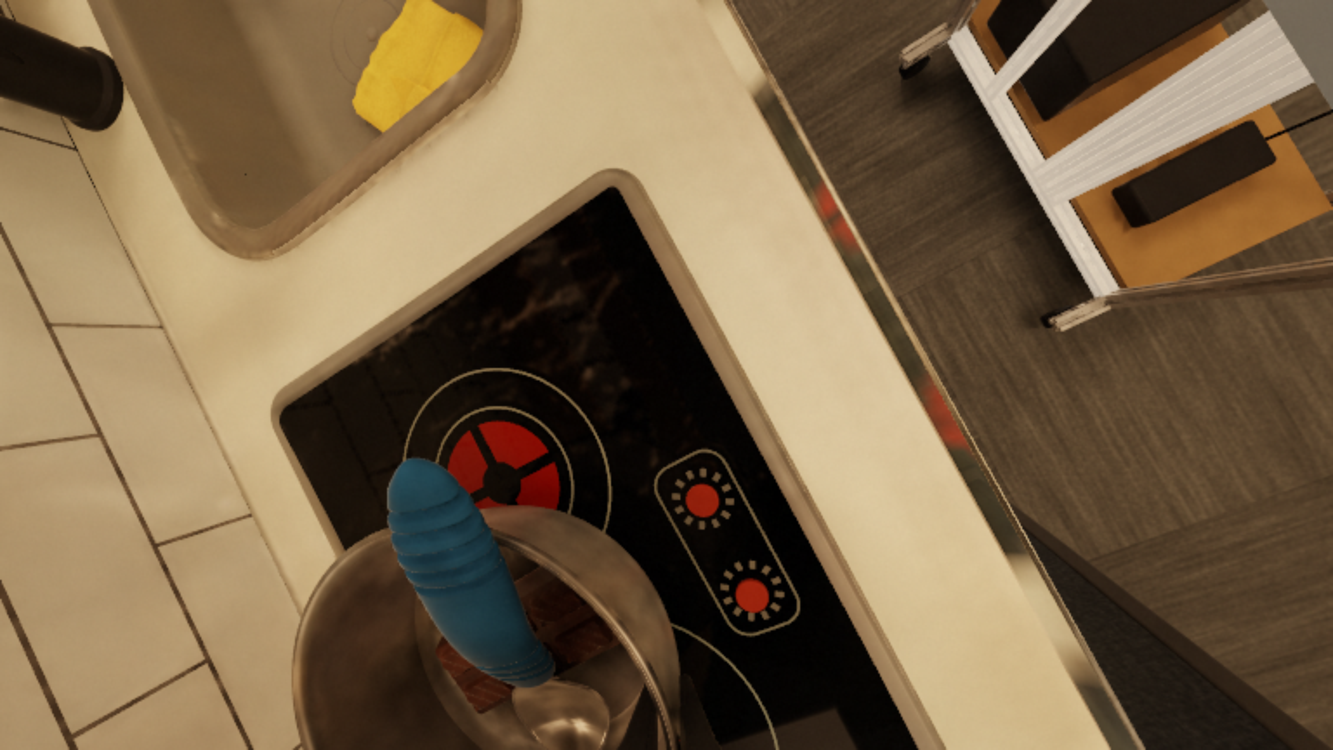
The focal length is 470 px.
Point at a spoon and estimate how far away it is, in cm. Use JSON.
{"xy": [441, 547], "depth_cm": 10.2}
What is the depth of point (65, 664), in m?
0.155
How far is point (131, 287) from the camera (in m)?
0.223
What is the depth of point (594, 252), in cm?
17.1
